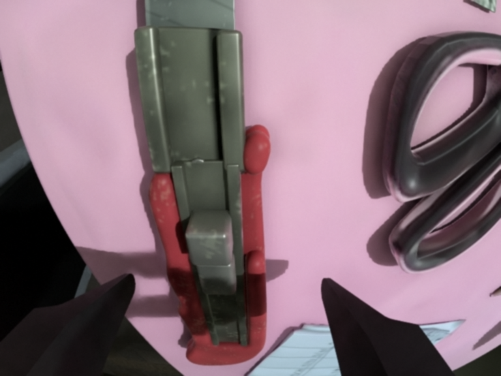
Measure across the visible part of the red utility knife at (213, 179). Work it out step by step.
Actual size ≈ 2.8 cm
Edges: (149, 186), (262, 175)
Apparent size = √((262 − 149)² + (186 − 175)²) = 114 px
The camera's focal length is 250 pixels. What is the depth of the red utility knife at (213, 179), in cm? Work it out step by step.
Depth = focal length × actual size ÷ apparent size = 250 × 2.8 ÷ 114 = 6.1 cm
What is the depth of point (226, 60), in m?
0.045
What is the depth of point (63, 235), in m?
0.251
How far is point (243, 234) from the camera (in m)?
0.072
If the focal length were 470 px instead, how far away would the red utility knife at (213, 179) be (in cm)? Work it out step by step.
Depth = focal length × actual size ÷ apparent size = 470 × 2.8 ÷ 114 = 11.5 cm
